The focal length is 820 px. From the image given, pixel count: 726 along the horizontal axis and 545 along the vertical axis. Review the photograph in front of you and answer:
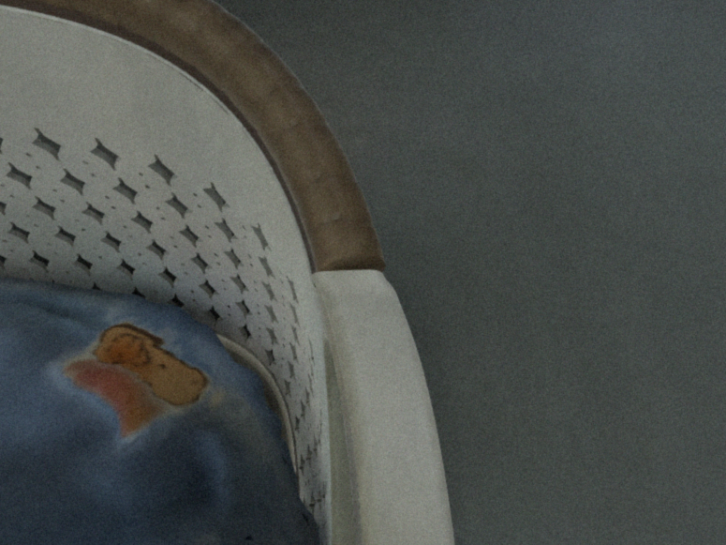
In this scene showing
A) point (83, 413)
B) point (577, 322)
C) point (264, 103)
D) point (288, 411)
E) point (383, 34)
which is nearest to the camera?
point (264, 103)

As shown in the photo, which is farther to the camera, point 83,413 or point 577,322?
point 577,322

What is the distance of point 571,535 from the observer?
0.807 feet

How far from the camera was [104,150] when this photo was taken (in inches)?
11.31

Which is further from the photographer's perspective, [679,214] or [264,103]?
[679,214]

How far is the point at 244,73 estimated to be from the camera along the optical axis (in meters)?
0.12

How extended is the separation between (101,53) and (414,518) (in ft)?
0.31

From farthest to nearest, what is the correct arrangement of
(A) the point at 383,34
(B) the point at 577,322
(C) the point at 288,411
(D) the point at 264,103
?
(A) the point at 383,34, (B) the point at 577,322, (C) the point at 288,411, (D) the point at 264,103

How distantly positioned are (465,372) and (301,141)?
0.16 m

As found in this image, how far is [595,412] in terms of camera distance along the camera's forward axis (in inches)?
10.12

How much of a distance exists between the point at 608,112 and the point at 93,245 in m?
0.18

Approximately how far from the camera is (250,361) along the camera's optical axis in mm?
256

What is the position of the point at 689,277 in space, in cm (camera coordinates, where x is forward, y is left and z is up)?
(27.1, -10.9, -0.2)

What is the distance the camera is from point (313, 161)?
114 mm

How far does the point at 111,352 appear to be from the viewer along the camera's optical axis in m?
0.20

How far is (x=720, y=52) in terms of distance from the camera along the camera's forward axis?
0.975 ft

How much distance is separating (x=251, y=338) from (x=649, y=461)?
12.9 cm

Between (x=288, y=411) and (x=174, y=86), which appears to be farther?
(x=288, y=411)

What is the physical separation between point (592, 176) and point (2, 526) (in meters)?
0.21

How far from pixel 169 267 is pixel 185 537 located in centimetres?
9.3

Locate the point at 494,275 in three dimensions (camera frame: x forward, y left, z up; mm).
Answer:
(272, -44, -1)

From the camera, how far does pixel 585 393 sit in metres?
0.26

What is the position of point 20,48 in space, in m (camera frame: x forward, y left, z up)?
(0.144, 0.060, 0.039)
